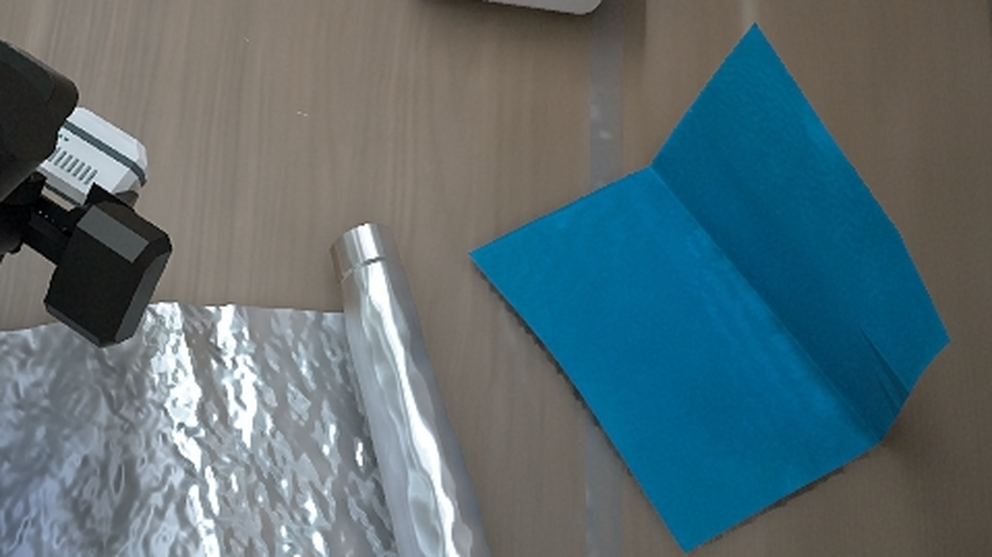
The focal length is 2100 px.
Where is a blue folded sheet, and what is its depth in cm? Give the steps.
Pixel: (682, 379)
Edges: (636, 171), (846, 463)
Apparent size = √((846 - 636)² + (463 - 171)²) = 360 px
Physical size ≈ 21.7 cm
Distance = focal length × physical size / apparent size = 2100 × 21.7 / 360 = 126.6 cm
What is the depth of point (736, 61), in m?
1.204
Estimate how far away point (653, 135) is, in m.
1.306
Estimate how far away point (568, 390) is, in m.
1.203
